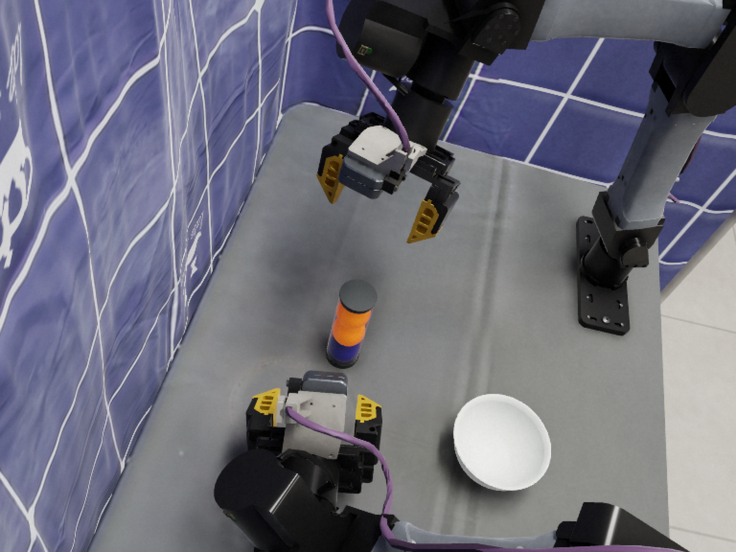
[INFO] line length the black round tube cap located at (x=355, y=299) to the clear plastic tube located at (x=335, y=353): 4.1 inches
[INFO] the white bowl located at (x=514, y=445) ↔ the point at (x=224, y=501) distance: 15.8 inches
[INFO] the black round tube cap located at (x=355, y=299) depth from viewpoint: 29.7 inches
